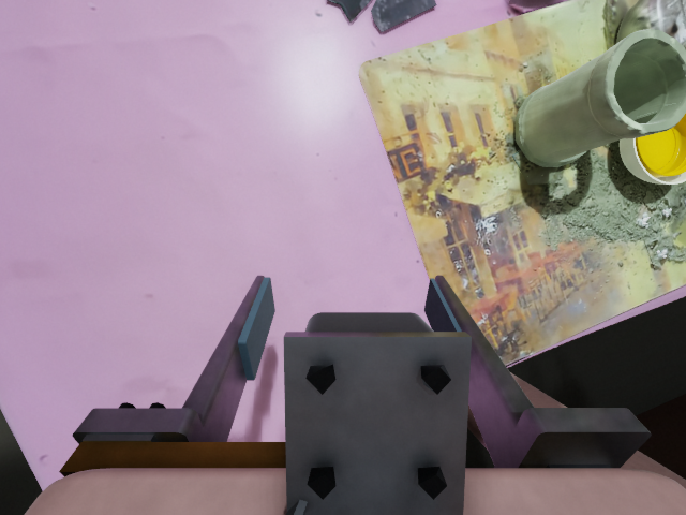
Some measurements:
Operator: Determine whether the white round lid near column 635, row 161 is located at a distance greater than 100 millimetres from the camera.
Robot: Yep.
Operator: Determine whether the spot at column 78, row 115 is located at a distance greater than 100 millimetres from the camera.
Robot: Yep.
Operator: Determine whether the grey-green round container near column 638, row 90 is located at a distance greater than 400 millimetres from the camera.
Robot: Nope.
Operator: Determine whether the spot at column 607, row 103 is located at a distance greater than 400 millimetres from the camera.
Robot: Nope.
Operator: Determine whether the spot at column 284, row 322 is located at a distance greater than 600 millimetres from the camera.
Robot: Nope.
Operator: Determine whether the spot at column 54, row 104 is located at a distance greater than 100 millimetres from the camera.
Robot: Yep.
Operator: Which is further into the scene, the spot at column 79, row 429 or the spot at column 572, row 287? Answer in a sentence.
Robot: The spot at column 572, row 287 is deeper.
